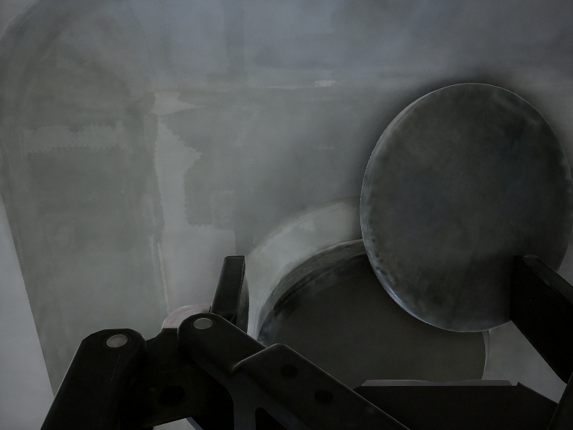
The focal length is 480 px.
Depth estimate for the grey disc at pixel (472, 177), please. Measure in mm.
Approx. 150 millimetres

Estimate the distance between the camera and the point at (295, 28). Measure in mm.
Approx. 137 millimetres

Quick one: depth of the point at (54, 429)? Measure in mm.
Approx. 80 millimetres

